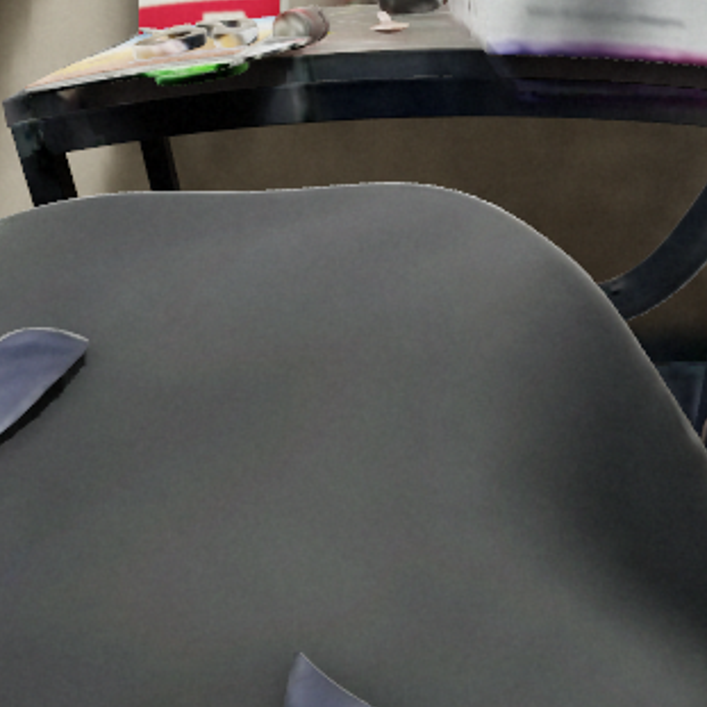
Between pixel (3, 521) and pixel (646, 594), the one that comes first in depth is pixel (646, 594).
Between pixel (314, 514) and pixel (210, 367), the one that comes first in depth is pixel (314, 514).
Between pixel (308, 223) and pixel (217, 471), the one that comes first in depth is pixel (217, 471).
The camera is separated from pixel (453, 214) by 38.0 cm.
The distance from pixel (308, 223) to pixel (3, 521) is 22.6 cm.
distance from pixel (314, 514) to pixel (210, 367) is roughly 9.1 cm
